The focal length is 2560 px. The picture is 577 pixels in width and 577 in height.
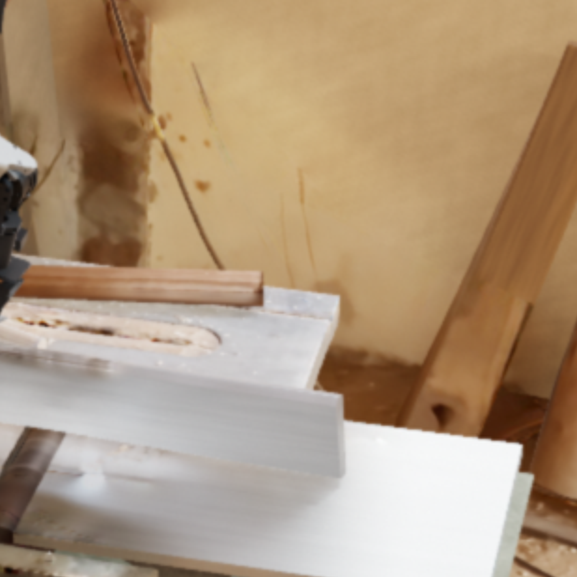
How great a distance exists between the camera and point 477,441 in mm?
3383

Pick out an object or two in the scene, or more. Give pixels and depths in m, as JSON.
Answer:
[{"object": "planer fence", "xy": [101, 408], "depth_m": 3.302}, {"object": "wooden handle blank", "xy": [163, 286], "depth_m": 3.656}, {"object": "leaning timber", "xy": [454, 404], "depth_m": 4.894}]

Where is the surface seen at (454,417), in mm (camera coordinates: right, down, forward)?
(317, 246, 4898)

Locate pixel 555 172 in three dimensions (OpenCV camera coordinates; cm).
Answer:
(49.6, -21.5, 478.0)

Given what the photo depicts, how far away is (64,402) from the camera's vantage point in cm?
331.1

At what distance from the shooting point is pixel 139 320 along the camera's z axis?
3.63 m

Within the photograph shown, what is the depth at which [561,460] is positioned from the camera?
4828 mm

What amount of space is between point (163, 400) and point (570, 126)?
169.2 cm

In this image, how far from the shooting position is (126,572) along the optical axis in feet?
10.14

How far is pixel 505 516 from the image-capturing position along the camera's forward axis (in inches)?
127.21

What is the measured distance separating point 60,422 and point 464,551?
0.56 metres

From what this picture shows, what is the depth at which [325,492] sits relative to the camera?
3264 millimetres

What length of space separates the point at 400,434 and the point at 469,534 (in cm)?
24.2

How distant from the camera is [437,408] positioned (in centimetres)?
490.0

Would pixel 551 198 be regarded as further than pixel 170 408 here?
Yes

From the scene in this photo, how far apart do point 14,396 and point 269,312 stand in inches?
19.58
